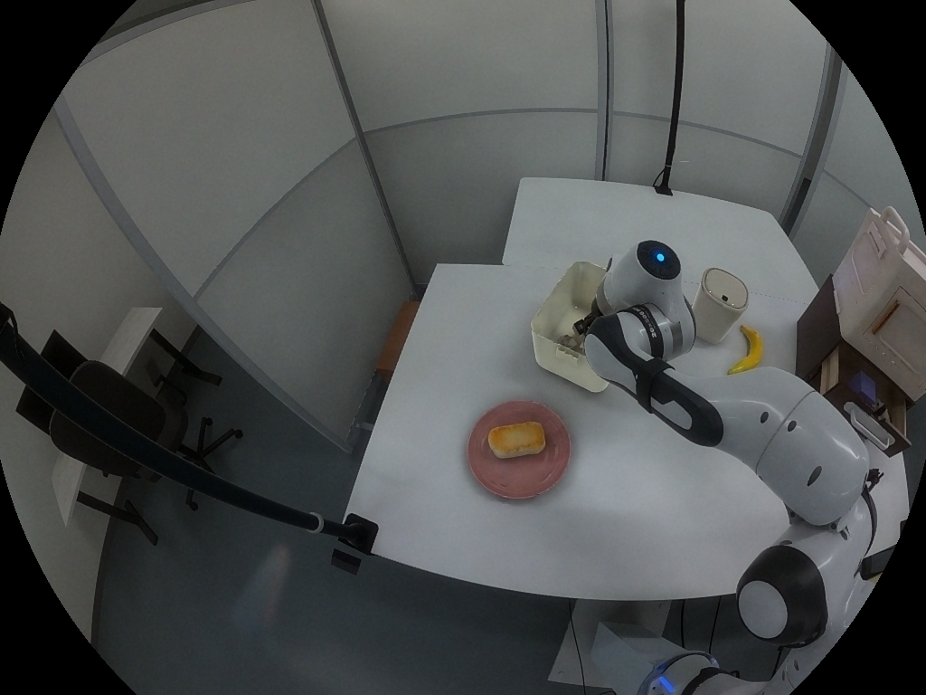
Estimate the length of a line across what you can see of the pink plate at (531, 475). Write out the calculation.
True span: about 20.1 cm
Opposite edges: (466, 449), (571, 449)
Apparent span = 571 - 466 = 105 px
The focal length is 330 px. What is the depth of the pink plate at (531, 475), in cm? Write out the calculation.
Depth = focal length * true span / apparent span = 330 * 20.1 / 105 = 63.2 cm
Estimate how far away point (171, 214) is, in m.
0.534
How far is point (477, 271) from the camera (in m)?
0.935
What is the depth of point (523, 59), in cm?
82.9
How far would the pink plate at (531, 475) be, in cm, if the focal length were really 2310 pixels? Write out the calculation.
Depth = focal length * true span / apparent span = 2310 * 20.1 / 105 = 442.2 cm
